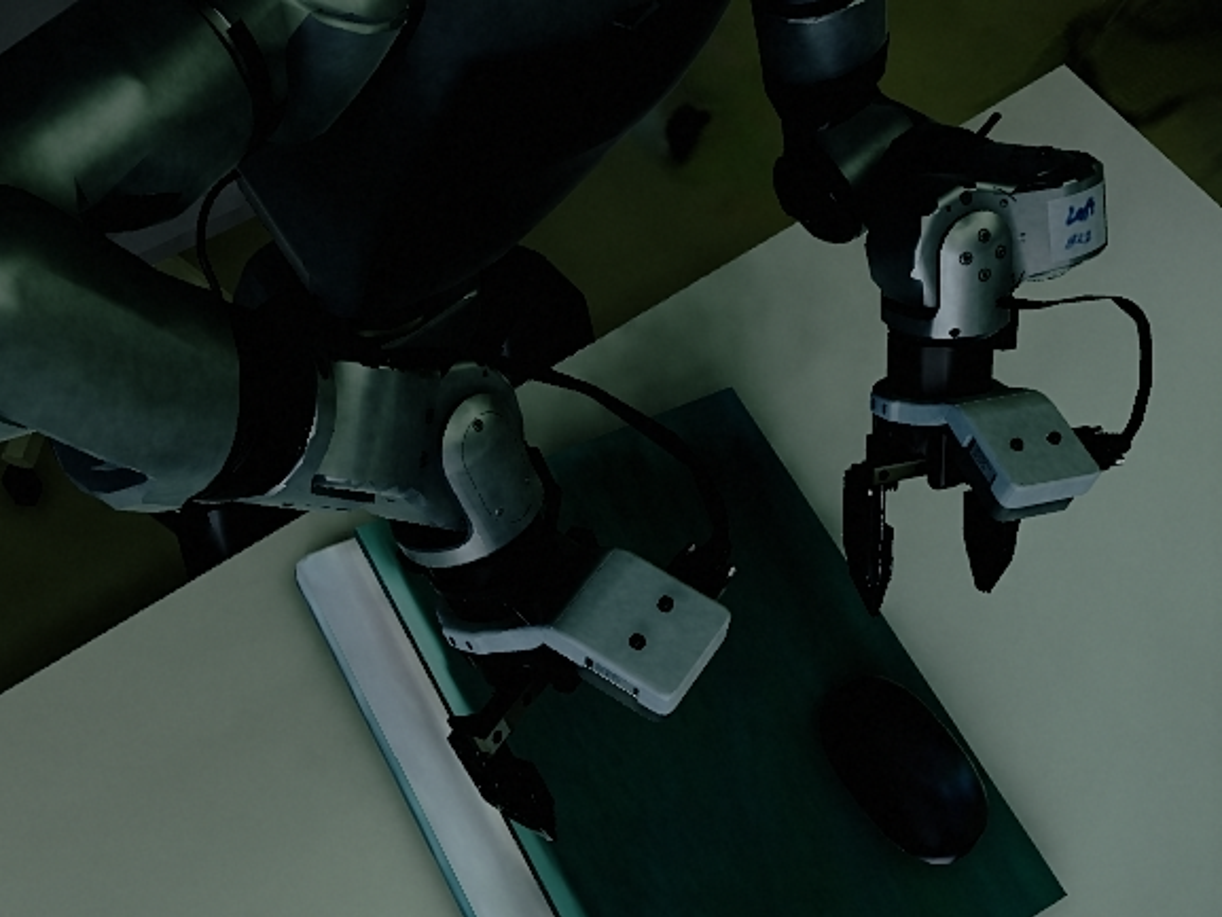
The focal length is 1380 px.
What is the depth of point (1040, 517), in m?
0.87
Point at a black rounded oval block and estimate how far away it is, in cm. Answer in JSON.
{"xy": [888, 784], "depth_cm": 70.3}
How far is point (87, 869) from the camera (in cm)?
64.3
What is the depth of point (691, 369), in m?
0.86
